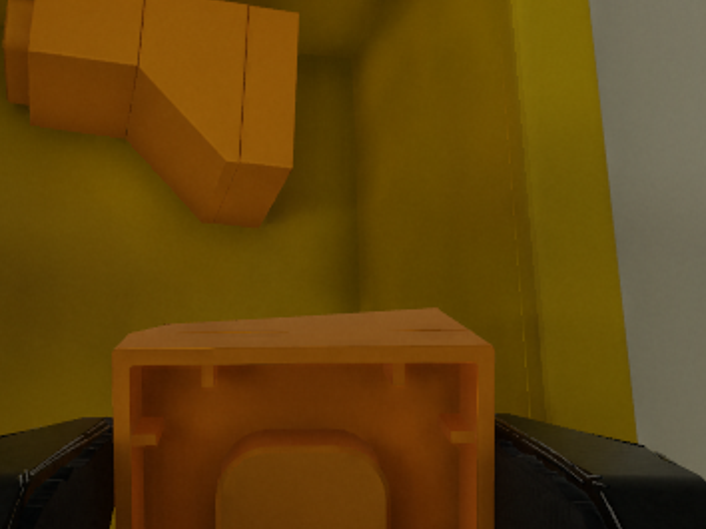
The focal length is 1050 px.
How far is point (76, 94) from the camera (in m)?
0.19
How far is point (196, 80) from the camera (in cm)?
17.9
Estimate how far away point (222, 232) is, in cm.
20.4
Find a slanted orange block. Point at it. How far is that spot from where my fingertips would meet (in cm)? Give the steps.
Where the fingertips would meet: at (298, 440), depth ≈ 9.2 cm
Slanted orange block: at (136, 76), depth ≈ 18.1 cm
Forward = object depth - fingertip depth = 18.1 - 9.2 = 8.9 cm
Right of the fingertips ≈ -2.5 cm
Down from the fingertips ≈ -4.8 cm
Distance = sqrt(forward^2 + right^2 + down^2) = sqrt(8.9^2 + (-2.5)^2 + (-4.8)^2) = 10.4 cm
